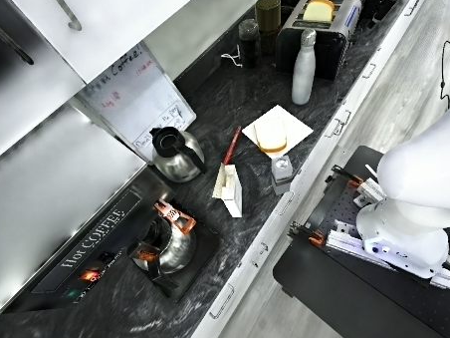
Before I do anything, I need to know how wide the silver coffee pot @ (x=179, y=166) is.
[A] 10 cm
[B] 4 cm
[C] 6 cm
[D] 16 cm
[D]
